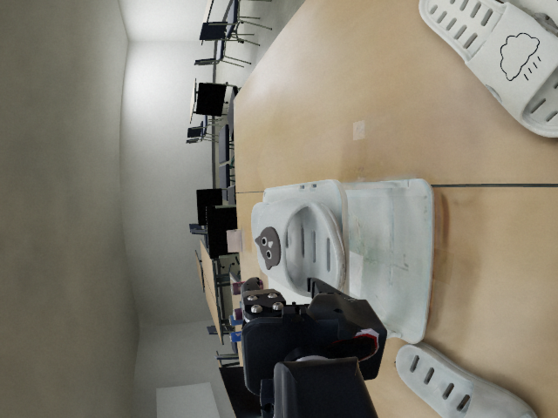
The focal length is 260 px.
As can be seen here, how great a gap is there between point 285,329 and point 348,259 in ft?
0.558

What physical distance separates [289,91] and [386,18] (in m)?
0.409

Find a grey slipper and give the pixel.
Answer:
[304, 243]

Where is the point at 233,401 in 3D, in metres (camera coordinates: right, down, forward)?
(-0.157, 0.661, 0.726)

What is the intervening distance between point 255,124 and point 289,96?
34.1 centimetres

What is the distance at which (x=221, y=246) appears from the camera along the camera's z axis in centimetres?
205.7

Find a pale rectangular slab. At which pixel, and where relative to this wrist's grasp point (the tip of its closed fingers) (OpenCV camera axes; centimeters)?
[232,240], offset (-25.4, 11.4, 118.4)

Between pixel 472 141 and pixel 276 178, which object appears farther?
pixel 276 178

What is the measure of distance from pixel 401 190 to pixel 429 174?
0.047 meters

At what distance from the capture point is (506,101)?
17.6cm

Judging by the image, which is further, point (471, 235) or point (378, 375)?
point (378, 375)

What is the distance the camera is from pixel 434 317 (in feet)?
1.034

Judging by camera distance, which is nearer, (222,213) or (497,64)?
(497,64)

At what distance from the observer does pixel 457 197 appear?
0.929ft

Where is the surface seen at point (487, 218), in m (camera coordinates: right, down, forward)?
(0.245, 0.011, 0.242)

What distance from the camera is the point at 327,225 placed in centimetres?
23.9

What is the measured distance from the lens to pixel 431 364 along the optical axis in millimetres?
294

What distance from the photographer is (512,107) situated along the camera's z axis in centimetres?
17.2

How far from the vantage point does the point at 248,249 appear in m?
1.277
